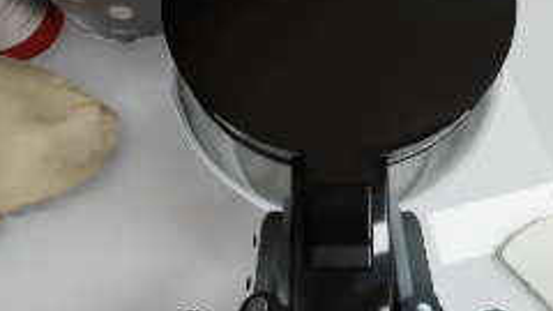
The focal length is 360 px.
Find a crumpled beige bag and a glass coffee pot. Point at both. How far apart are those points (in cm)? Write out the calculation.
Crumpled beige bag: at (12, 114), depth ~ 26.4 cm
Glass coffee pot: at (328, 88), depth ~ 10.7 cm
Difference in the image plane ~ 23.2 cm
Depth difference = 26.4 - 10.7 = 15.7 cm
Distance = sqrt(difference in the image plane**2 + depth difference**2) = sqrt(23.2**2 + 15.7**2) = 28.0 cm
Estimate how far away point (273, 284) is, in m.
0.106
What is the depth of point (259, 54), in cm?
11.0
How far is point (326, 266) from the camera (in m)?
0.094
